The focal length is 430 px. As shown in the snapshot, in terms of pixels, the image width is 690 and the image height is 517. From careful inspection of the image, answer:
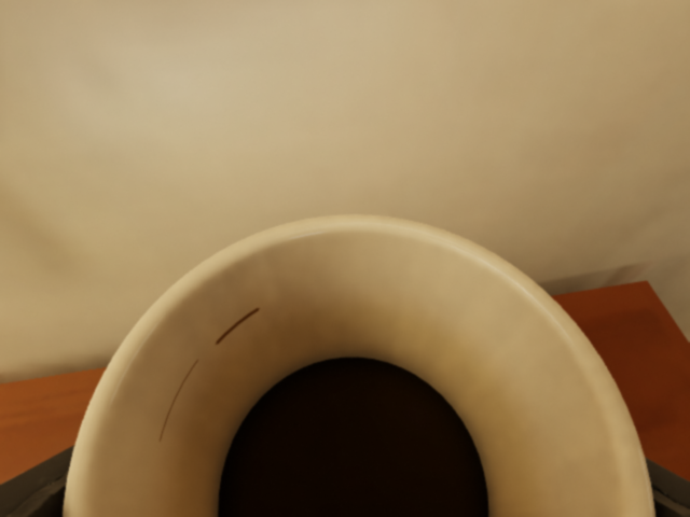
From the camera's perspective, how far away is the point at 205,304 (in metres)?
0.081

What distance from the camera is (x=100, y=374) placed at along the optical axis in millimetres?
186

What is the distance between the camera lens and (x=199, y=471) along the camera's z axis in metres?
0.101

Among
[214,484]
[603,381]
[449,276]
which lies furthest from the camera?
[214,484]

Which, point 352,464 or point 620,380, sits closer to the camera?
point 352,464

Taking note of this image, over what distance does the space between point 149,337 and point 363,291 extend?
4.9 cm

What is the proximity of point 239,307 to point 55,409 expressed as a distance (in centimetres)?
14.2

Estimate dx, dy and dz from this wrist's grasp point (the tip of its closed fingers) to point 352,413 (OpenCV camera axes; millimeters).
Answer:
(0, 7, 30)

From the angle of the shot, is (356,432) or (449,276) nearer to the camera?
(449,276)

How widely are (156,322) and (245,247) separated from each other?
0.066 feet

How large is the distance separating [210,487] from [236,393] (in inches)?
0.92

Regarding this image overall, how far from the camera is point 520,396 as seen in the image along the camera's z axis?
8.9cm

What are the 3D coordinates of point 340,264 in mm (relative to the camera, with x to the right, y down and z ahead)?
(-1, 1, 93)

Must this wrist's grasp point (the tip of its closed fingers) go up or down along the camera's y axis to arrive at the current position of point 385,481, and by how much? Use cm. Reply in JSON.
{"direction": "down", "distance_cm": 2.2}

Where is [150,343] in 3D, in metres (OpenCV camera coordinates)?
(-0.032, 0.014, 0.071)

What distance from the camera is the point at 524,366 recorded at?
8.4cm

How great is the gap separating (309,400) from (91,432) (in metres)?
0.074

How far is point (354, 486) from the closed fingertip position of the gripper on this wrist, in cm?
3.0

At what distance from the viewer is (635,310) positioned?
0.674 feet

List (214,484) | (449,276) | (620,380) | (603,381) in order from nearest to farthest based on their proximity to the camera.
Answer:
(603,381)
(449,276)
(214,484)
(620,380)

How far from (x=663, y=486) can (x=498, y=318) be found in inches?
1.37

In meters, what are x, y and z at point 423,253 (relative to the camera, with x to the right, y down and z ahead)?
(0.016, -0.001, 0.085)

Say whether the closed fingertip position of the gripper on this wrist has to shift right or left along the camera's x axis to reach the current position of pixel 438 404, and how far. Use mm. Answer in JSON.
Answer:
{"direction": "right", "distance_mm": 26}

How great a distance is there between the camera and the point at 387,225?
0.083 metres

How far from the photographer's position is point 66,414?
0.580 feet

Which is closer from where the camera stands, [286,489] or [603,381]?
[603,381]

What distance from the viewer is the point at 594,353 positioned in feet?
0.221
